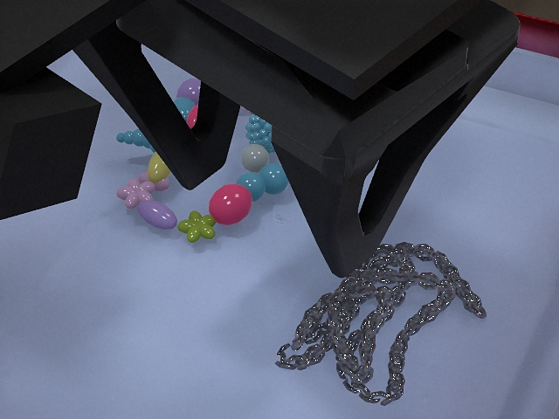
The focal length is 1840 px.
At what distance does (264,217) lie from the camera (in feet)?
1.788

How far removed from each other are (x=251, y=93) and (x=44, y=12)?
5.8 cm

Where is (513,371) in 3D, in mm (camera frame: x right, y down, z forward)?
(63, 44, 500)

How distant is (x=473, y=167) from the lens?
0.557 metres

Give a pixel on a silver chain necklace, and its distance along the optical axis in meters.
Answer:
(346, 295), 0.513 meters

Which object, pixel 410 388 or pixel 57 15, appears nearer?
pixel 57 15

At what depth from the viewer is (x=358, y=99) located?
0.395 m

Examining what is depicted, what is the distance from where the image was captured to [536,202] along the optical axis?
54.5cm

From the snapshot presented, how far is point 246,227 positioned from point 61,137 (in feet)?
0.611

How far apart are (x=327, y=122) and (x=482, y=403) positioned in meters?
0.131

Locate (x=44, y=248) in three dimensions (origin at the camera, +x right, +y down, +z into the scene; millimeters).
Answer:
(-69, 11, 540)

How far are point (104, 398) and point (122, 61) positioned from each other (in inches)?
4.06

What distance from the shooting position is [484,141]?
56.3 centimetres

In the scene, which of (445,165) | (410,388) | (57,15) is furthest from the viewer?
(445,165)

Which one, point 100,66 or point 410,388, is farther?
point 410,388

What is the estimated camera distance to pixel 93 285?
0.529m

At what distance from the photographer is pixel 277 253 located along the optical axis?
53.5cm

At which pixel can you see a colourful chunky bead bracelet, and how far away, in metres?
(235,209), 0.534 metres

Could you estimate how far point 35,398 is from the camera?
1.643ft
